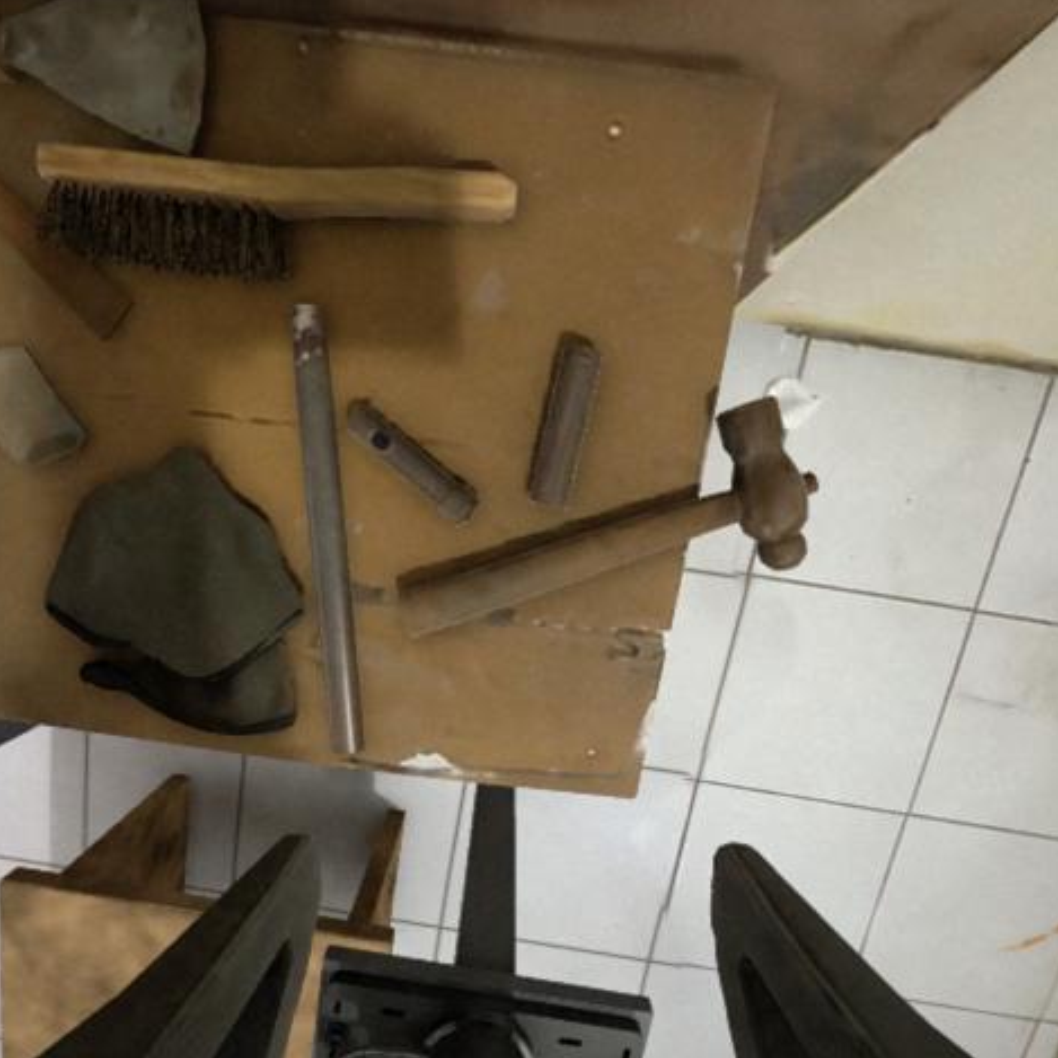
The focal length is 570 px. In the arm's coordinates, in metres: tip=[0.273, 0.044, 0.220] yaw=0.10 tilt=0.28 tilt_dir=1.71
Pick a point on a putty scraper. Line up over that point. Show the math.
Putty scraper: pixel (156, 48)
Going straight down, the gripper lands at: (513, 603)
Gap right in the image ~ -0.168 m
Gap up in the image ~ 0.248 m
Image right, in the arm's axes = (cos(yaw), sin(yaw)) = (cos(0.10), sin(0.10)) = (0.995, 0.100)
Image up, in the arm's axes = (-sin(yaw), cos(yaw)) = (-0.100, 0.995)
Move = gap right * image right + gap up * image up = -0.168 * (0.995, 0.100) + 0.248 * (-0.100, 0.995) = (-0.192, 0.230) m
Target = tip + move = (0.273, 0.044) + (-0.192, 0.230) = (0.081, 0.274) m
Distance to move = sqrt((-0.192)**2 + 0.230**2) = 0.300 m
Lined up already (within 0.02 m)? 0.300 >= 0.02, so no
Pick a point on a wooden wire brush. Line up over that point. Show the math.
Wooden wire brush: pixel (247, 213)
Going straight down, the gripper lands at: (513, 603)
Gap right in the image ~ -0.125 m
Gap up in the image ~ 0.176 m
Image right, in the arm's axes = (cos(yaw), sin(yaw)) = (cos(0.10), sin(0.10)) = (0.995, 0.100)
Image up, in the arm's axes = (-sin(yaw), cos(yaw)) = (-0.100, 0.995)
Move = gap right * image right + gap up * image up = -0.125 * (0.995, 0.100) + 0.176 * (-0.100, 0.995) = (-0.142, 0.163) m
Target = tip + move = (0.273, 0.044) + (-0.142, 0.163) = (0.131, 0.207) m
Distance to move = sqrt((-0.142)**2 + 0.163**2) = 0.216 m
Lined up already (within 0.02 m)? 0.216 >= 0.02, so no
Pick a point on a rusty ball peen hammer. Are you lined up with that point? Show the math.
Rusty ball peen hammer: pixel (774, 492)
Going straight down, the gripper lands at: (513, 603)
Gap right in the image ~ 0.120 m
Gap up in the image ~ 0.059 m
Image right, in the arm's axes = (cos(yaw), sin(yaw)) = (cos(0.10), sin(0.10)) = (0.995, 0.100)
Image up, in the arm's axes = (-sin(yaw), cos(yaw)) = (-0.100, 0.995)
Move = gap right * image right + gap up * image up = 0.120 * (0.995, 0.100) + 0.059 * (-0.100, 0.995) = (0.113, 0.071) m
Target = tip + move = (0.273, 0.044) + (0.113, 0.071) = (0.386, 0.115) m
Distance to move = sqrt(0.113**2 + 0.071**2) = 0.133 m
Lined up (within 0.02 m)? 0.133 >= 0.02, so no
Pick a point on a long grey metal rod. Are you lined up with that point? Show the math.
Long grey metal rod: pixel (316, 366)
Going straight down, the gripper lands at: (513, 603)
Gap right in the image ~ -0.101 m
Gap up in the image ~ 0.115 m
Image right, in the arm's axes = (cos(yaw), sin(yaw)) = (cos(0.10), sin(0.10)) = (0.995, 0.100)
Image up, in the arm's axes = (-sin(yaw), cos(yaw)) = (-0.100, 0.995)
Move = gap right * image right + gap up * image up = -0.101 * (0.995, 0.100) + 0.115 * (-0.100, 0.995) = (-0.112, 0.104) m
Target = tip + move = (0.273, 0.044) + (-0.112, 0.104) = (0.161, 0.148) m
Distance to move = sqrt((-0.112)**2 + 0.104**2) = 0.153 m
Lined up (within 0.02 m)? 0.153 >= 0.02, so no
